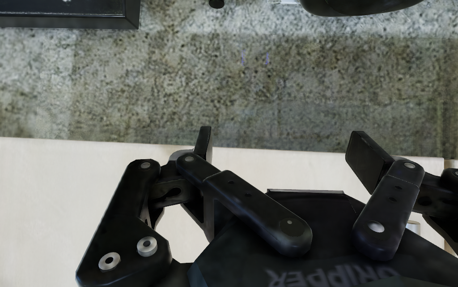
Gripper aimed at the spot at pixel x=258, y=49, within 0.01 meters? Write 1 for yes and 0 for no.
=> 0
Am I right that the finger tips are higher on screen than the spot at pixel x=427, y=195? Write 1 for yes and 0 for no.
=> 1
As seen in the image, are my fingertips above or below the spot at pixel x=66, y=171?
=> above
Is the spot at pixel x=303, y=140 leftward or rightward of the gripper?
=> right
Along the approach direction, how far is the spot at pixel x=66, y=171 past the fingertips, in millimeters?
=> about 31 millimeters
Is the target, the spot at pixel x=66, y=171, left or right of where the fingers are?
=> left
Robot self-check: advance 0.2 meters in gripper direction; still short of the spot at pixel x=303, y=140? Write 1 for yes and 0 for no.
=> 1
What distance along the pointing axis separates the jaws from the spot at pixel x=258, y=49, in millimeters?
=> about 400 millimeters
